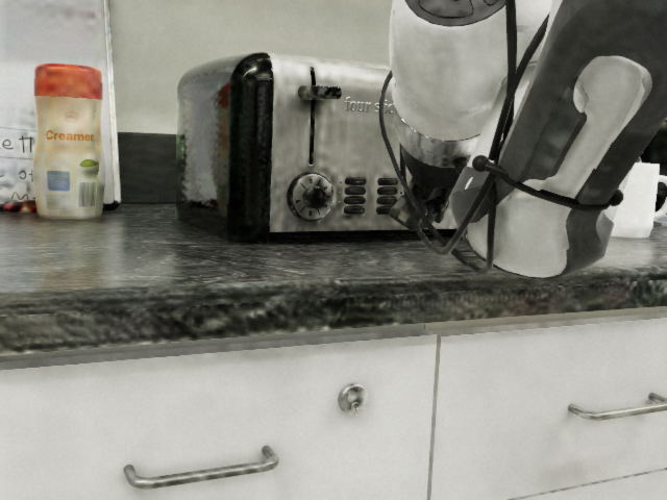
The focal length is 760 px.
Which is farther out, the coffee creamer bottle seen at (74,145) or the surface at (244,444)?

The coffee creamer bottle seen at (74,145) is deeper.

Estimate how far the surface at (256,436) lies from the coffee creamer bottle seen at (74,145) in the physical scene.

44.9 cm or so.

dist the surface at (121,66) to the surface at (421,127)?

It comes to 66.0 cm.

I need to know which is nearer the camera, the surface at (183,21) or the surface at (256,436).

It looks like the surface at (256,436) is nearer.

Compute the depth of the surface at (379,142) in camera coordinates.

Around 78.1 cm.

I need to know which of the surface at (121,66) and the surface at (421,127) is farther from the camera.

My answer is the surface at (121,66).

